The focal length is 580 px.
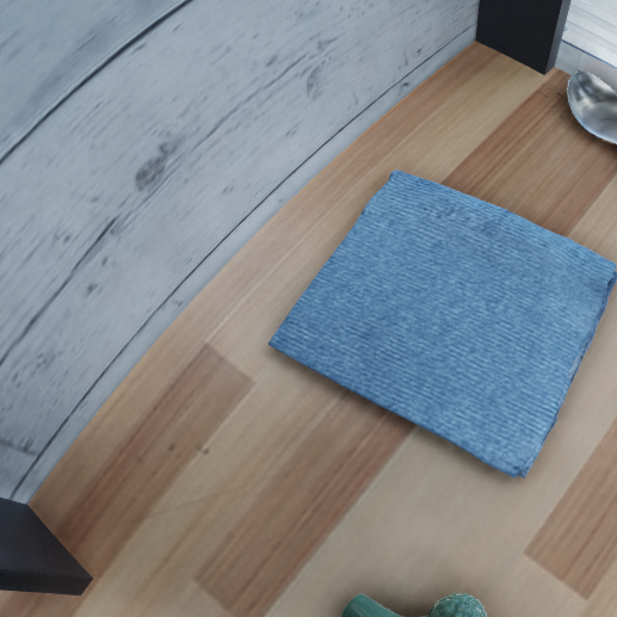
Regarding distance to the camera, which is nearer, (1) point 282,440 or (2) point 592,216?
(1) point 282,440

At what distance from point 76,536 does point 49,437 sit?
1.62 inches

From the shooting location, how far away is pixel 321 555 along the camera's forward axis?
0.194 meters

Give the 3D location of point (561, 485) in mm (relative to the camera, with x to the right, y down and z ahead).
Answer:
(91, 62, 190)

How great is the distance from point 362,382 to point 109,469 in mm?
108

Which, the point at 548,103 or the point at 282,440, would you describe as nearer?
the point at 282,440

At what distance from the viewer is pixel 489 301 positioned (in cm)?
22.0

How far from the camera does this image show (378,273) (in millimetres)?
233

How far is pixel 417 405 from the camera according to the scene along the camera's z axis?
0.207m

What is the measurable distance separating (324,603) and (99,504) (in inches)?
3.89

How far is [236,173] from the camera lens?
22.4 centimetres

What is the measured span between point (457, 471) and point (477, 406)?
0.025m

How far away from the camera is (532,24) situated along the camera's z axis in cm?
25.9

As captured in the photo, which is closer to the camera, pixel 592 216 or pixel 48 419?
pixel 48 419

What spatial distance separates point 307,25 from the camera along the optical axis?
200mm

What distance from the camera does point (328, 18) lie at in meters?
0.205

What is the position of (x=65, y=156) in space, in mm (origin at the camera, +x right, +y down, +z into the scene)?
(-70, -45, 157)

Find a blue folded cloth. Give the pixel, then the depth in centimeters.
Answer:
(440,290), 22.6 centimeters
